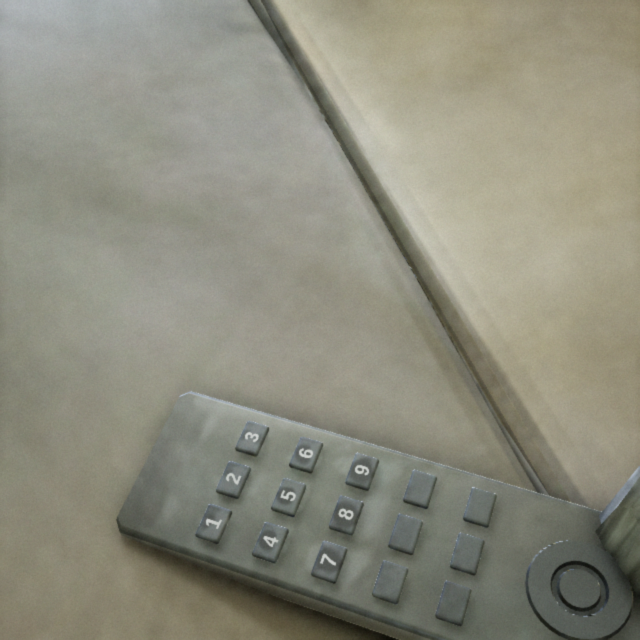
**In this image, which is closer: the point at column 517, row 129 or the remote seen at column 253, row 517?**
I'd say the remote seen at column 253, row 517.

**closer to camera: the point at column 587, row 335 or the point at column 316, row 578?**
The closer one is the point at column 316, row 578.

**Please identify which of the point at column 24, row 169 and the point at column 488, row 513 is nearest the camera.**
The point at column 488, row 513 is closest.

